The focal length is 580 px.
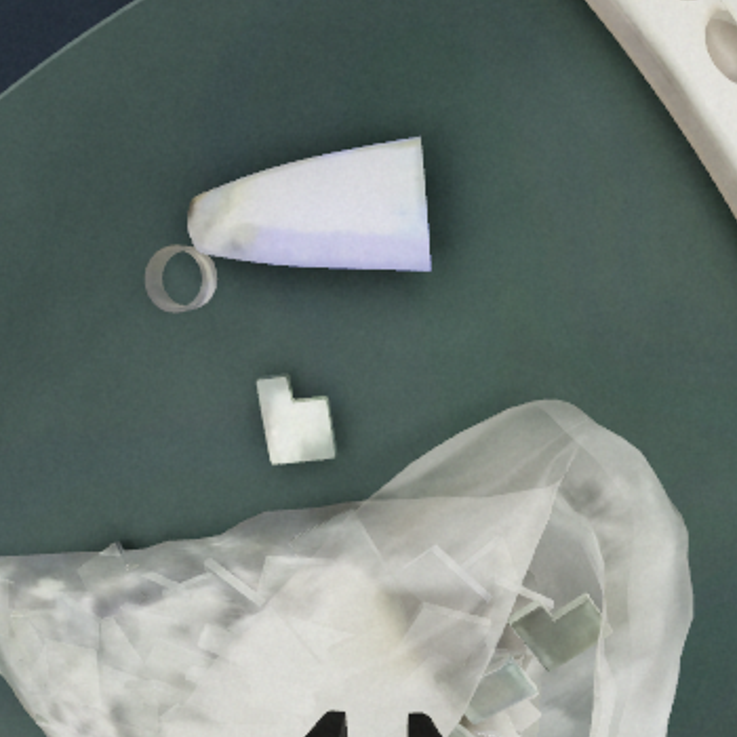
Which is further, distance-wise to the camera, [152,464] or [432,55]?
[152,464]

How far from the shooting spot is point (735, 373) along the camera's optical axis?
0.458 feet

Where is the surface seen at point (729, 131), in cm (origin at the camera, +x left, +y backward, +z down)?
(-9.0, -11.7, -5.8)

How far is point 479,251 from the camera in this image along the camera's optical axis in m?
0.137

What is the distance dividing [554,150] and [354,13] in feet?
0.202

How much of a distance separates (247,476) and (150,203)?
7.5 cm

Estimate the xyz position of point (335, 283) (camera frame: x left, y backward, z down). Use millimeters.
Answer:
(8, -140, -21)

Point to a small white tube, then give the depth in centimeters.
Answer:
(384,188), 11.8 centimeters

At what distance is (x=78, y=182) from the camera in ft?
0.453

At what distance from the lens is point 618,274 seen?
137mm

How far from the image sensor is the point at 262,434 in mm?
147

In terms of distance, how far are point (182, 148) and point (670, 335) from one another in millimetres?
135

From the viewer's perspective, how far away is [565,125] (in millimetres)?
131

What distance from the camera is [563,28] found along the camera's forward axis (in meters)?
0.126

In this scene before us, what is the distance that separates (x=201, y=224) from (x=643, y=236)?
0.108 m

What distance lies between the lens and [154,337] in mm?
144
